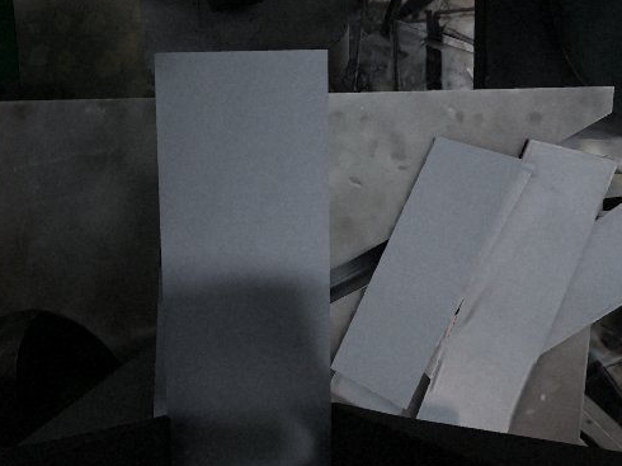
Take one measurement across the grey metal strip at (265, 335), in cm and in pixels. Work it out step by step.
Physical span: about 3.6 cm
Endpoints: (163, 338), (329, 334)
Span in the image = sqrt((329 - 163)^2 + (338 - 334)^2) = 166 px
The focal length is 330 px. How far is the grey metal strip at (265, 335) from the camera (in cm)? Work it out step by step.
Depth = focal length * physical span / span in the image = 330 * 3.6 / 166 = 7.2 cm
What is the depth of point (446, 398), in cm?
22.1
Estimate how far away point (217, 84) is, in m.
0.07
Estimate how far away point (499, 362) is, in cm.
21.3
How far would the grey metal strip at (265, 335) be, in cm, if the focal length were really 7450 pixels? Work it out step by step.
Depth = focal length * physical span / span in the image = 7450 * 3.6 / 166 = 161.6 cm
